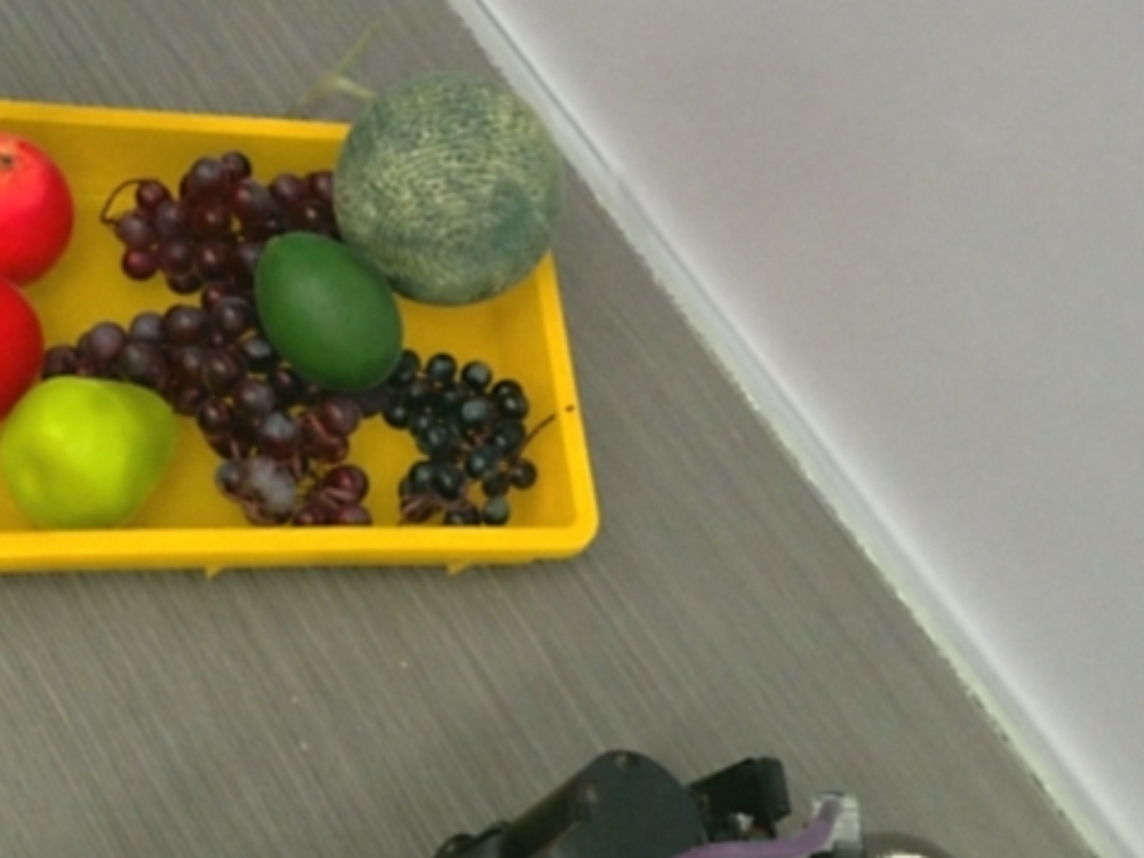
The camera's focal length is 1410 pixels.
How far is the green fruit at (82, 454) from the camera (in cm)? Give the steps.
Real size: about 7.7 cm
Opposite edges: (2, 431), (161, 478)
Apparent size = sqrt((161 - 2)^2 + (478 - 431)^2) = 166 px
Distance = focal length * real size / apparent size = 1410 * 7.7 / 166 = 65.4 cm
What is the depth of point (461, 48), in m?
0.922
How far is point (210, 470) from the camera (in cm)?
72.4
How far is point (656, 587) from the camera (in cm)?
76.0
